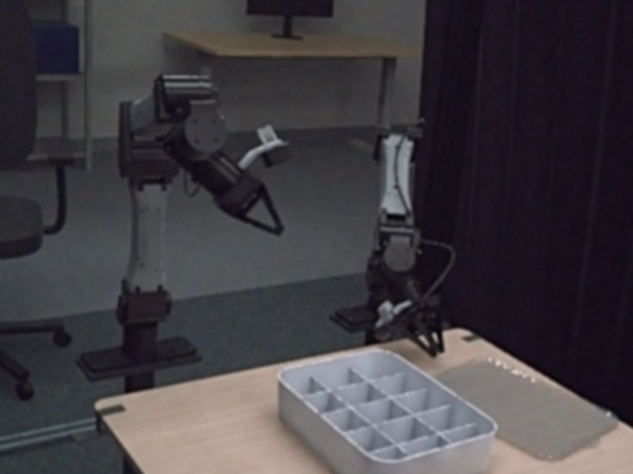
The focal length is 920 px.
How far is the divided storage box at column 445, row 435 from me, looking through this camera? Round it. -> approximately 1.4 meters
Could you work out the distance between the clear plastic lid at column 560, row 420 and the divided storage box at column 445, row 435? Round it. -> approximately 0.3 meters
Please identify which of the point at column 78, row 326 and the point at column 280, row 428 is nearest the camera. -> the point at column 280, row 428
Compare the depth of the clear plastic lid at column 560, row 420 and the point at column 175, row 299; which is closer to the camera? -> the clear plastic lid at column 560, row 420
